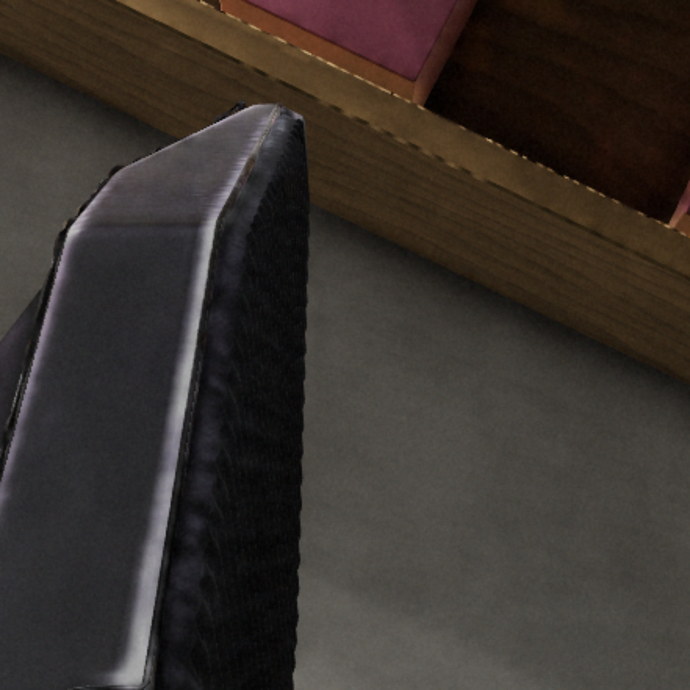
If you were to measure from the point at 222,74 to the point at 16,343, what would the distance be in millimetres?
88

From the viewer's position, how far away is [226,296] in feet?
0.230

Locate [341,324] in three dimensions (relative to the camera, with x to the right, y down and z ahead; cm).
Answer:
(0.0, -0.2, 18.5)

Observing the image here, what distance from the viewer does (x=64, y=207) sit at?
18.8 cm

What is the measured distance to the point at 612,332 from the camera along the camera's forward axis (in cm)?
17.9

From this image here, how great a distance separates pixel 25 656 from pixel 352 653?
0.124 meters

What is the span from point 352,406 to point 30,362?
0.116m

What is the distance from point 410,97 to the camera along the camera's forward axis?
6.85 inches

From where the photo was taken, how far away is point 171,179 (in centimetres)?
8.2

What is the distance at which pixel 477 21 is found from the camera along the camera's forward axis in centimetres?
18.8

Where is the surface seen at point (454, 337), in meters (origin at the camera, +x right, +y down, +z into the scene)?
(0.012, -0.001, 0.185)

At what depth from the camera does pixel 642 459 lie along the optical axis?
0.182 m

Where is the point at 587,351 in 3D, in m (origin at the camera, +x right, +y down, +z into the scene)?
(0.027, 0.001, 0.185)

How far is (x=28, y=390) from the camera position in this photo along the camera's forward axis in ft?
0.217

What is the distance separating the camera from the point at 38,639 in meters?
0.056
